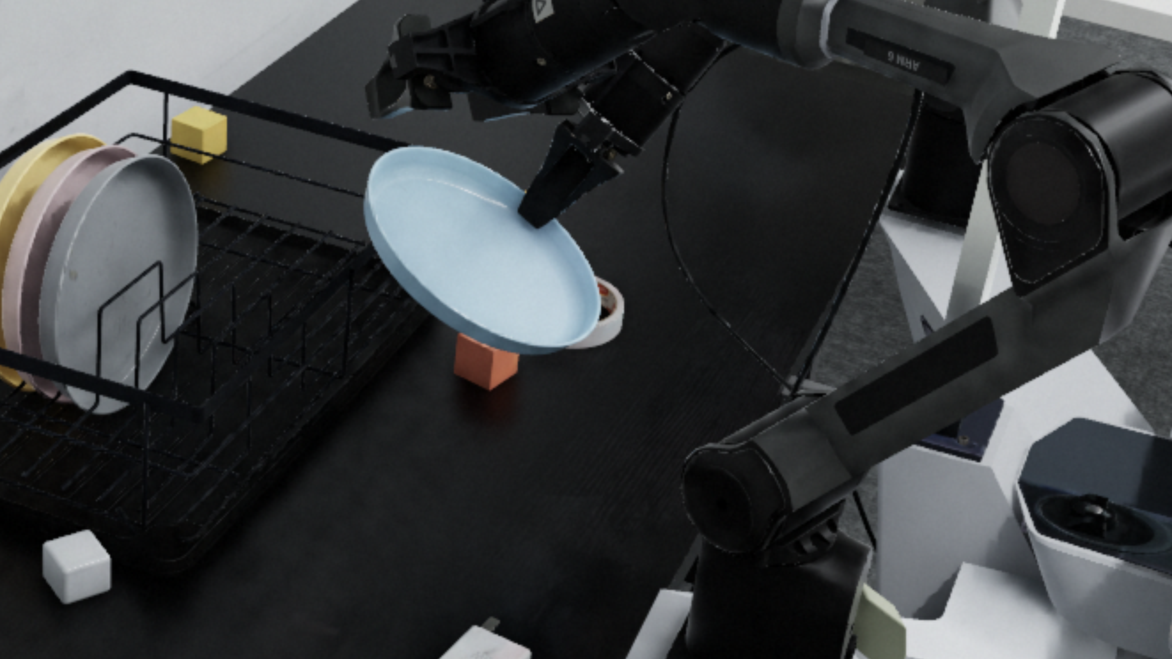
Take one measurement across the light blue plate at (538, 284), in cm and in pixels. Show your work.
Actual size ≈ 18.2 cm
Opposite edges: (375, 161), (576, 341)
Size in the image = √((576 - 375)² + (341 - 161)²) = 270 px
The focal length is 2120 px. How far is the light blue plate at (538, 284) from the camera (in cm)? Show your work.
Depth = focal length · actual size / size in the image = 2120 · 18.2 / 270 = 142.9 cm
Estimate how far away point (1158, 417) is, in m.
2.973
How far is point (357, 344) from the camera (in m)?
1.610
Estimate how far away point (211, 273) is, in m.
1.671
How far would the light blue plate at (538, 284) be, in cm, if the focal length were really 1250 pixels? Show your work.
Depth = focal length · actual size / size in the image = 1250 · 18.2 / 270 = 84.3 cm
